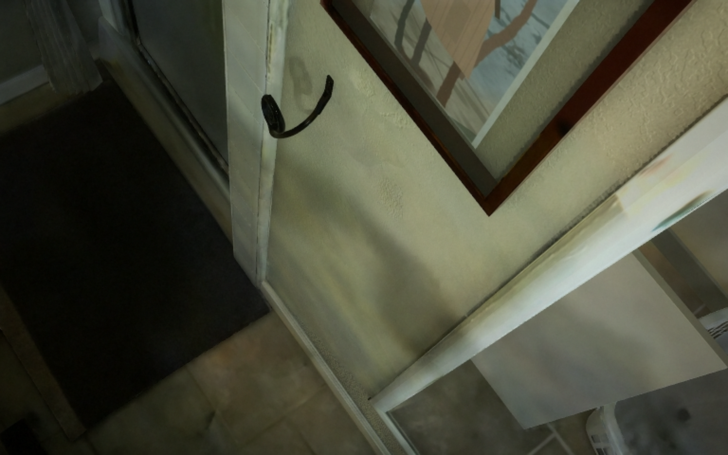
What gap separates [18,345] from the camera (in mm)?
1988

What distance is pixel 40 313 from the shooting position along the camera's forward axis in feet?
6.649

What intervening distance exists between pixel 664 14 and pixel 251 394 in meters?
1.788

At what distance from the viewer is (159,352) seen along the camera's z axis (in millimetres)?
2038

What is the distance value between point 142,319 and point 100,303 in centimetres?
12.8

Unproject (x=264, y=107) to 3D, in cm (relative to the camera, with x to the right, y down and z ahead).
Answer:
(-12.6, -15.3, 93.5)

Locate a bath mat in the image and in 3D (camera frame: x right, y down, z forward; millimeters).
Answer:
[71,226], at (-849, -4, 2126)

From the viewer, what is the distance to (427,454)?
1.698 meters

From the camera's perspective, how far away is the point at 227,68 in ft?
4.026

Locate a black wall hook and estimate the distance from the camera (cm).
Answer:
[273,125], 94.9 cm

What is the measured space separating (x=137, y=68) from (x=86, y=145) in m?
0.290

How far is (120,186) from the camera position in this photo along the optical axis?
2191 millimetres

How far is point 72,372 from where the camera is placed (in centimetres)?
198.5

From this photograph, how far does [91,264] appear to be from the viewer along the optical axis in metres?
2.095

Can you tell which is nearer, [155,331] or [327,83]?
[327,83]

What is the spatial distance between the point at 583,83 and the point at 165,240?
1.798 meters

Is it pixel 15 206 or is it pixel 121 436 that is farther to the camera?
pixel 15 206

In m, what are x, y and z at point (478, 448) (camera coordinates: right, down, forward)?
(0.268, 0.520, 1.720)

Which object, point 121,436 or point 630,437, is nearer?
point 630,437
